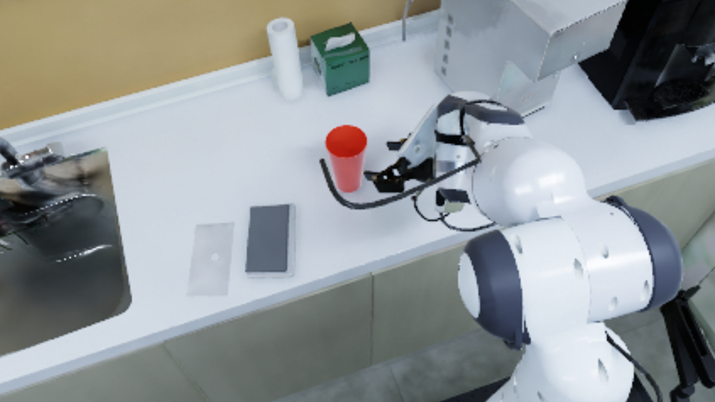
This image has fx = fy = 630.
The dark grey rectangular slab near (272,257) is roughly 10cm across.
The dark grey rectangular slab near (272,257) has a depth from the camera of 130cm.
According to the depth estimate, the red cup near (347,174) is 133cm from the camera.
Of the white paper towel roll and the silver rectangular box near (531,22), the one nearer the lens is the silver rectangular box.
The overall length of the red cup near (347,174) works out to 15cm.
